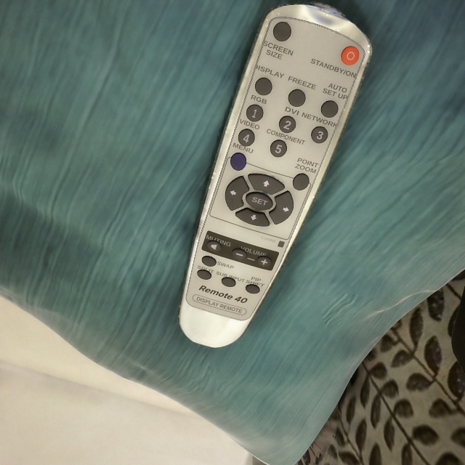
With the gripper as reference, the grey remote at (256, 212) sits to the right.
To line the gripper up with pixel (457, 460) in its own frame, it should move 12.5 centimeters to the right and 19.9 centimeters down.
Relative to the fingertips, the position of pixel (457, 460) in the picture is lower.
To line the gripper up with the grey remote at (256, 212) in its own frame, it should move 1.2 centimeters to the right and 5.4 centimeters down.
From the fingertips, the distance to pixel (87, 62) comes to 15.8 centimeters.
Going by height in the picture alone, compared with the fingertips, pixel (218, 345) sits lower.
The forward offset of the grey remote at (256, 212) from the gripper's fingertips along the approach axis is 12.5 centimeters.
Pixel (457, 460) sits 25.9 centimeters from the gripper's fingertips.
